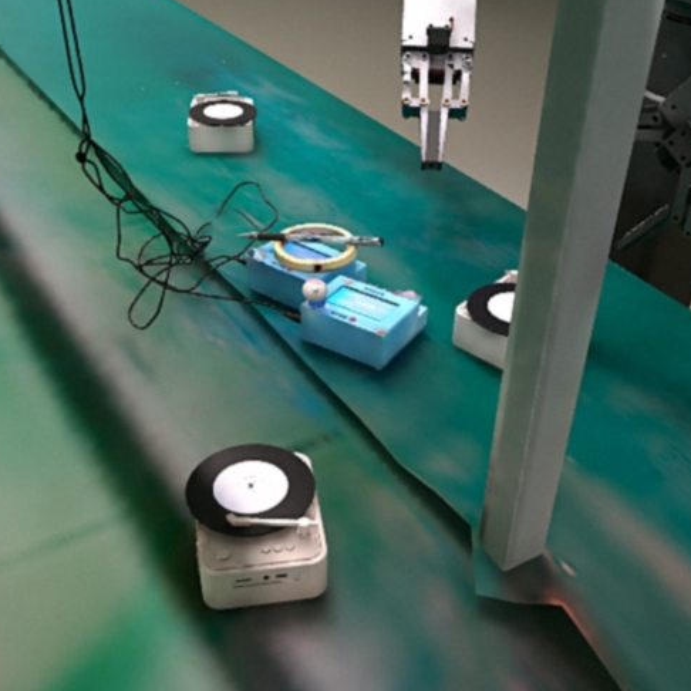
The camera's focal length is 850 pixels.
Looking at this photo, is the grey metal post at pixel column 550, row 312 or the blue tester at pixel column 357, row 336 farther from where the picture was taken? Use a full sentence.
Looking at the grey metal post at pixel column 550, row 312 and the blue tester at pixel column 357, row 336, the one further back is the blue tester.
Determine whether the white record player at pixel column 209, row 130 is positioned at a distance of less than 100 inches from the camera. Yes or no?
yes
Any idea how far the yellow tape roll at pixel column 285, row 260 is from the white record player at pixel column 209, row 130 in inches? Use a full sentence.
Measured point to point, the yellow tape roll at pixel column 285, row 260 and the white record player at pixel column 209, row 130 are 17.6 inches apart.
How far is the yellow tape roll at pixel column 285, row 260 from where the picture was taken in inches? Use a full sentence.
The estimated depth of the yellow tape roll at pixel column 285, row 260 from the camera is 37.2 inches.
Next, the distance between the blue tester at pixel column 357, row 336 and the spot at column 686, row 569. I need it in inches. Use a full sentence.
A string stretched from the blue tester at pixel column 357, row 336 to the spot at column 686, row 569 would measure 14.9 inches.
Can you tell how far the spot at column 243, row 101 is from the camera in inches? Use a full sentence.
The image puts the spot at column 243, row 101 at a depth of 54.7 inches.
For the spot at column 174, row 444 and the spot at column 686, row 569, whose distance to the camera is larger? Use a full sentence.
Given the spot at column 174, row 444 and the spot at column 686, row 569, the farther one from the lens is the spot at column 174, row 444.
